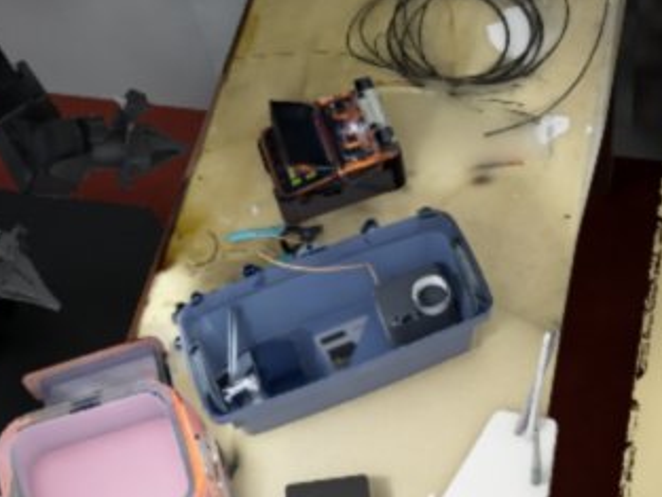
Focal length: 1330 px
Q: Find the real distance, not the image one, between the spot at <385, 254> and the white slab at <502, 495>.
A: 0.35 m
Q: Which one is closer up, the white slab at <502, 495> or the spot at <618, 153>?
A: the white slab at <502, 495>
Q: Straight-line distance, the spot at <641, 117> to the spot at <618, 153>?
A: 0.14 m
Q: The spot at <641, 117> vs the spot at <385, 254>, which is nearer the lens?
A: the spot at <385, 254>
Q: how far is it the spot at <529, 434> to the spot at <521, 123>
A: 0.50 m
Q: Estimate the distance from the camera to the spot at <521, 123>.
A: 1.97 m
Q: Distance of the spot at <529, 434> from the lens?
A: 1.70 m
